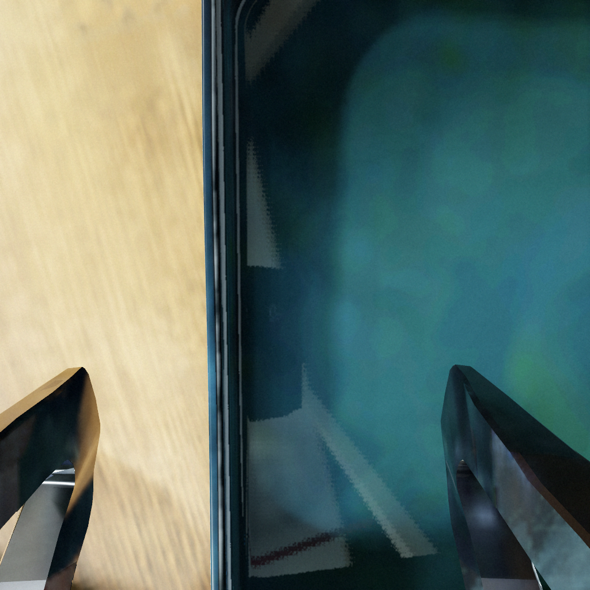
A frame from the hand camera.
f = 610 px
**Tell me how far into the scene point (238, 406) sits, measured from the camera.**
~0.151 meters

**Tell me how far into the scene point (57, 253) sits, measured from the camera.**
~0.146 meters

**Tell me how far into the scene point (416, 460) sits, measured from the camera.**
~0.165 meters

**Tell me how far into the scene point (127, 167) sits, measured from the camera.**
~0.147 meters

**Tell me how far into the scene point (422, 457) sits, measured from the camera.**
~0.166 meters

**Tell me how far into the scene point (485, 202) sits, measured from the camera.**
~0.158 meters

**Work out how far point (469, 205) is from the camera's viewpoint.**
~0.157 meters

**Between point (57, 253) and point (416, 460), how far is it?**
~0.106 meters

